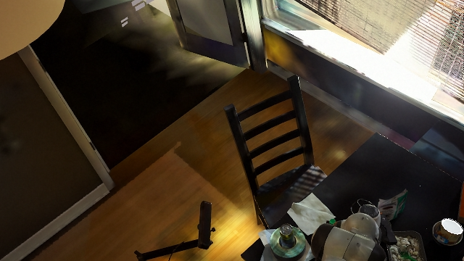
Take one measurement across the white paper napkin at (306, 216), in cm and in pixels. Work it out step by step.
True size ≈ 16.1 cm
Endpoints: (297, 224), (323, 203)
Size in the image = √((323 - 297)² + (224 - 203)²) = 33 px
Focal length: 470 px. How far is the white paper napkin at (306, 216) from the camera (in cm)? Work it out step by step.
Distance from the camera = focal length × true size / size in the image = 470 × 16.1 / 33 = 229.3 cm
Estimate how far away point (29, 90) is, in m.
2.631
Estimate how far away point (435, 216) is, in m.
2.060
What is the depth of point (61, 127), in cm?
289.3
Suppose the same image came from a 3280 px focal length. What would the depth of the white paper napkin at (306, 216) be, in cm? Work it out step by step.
Distance from the camera = focal length × true size / size in the image = 3280 × 16.1 / 33 = 1600.2 cm
